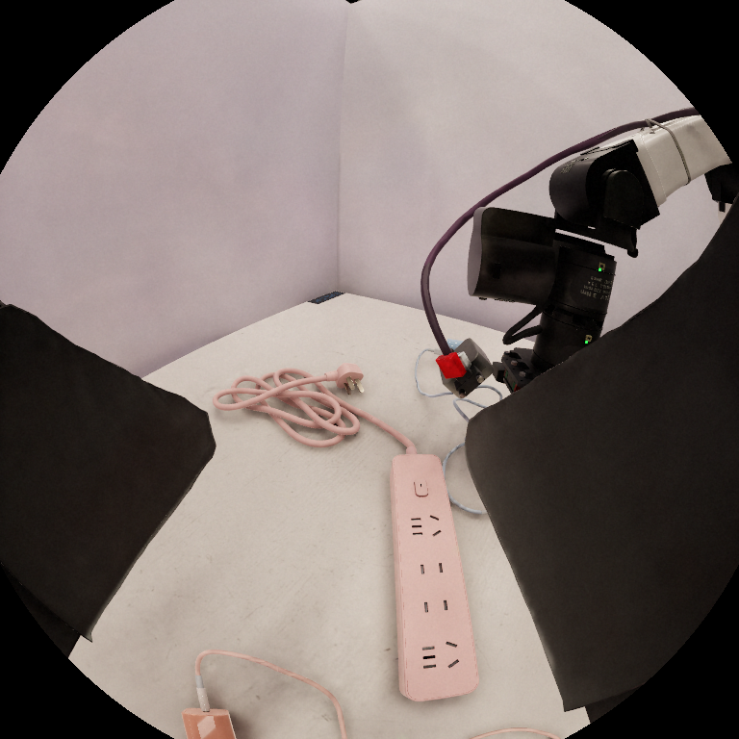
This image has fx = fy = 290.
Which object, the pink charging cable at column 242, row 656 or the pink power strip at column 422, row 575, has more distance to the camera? the pink power strip
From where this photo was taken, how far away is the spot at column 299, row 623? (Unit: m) 0.14 m
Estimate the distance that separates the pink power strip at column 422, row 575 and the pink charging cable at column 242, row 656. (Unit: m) 0.12 m
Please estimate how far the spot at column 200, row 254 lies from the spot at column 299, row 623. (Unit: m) 0.56 m
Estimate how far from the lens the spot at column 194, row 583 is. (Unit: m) 0.15 m
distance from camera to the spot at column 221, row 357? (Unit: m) 0.44 m
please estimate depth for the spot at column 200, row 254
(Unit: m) 0.44 m
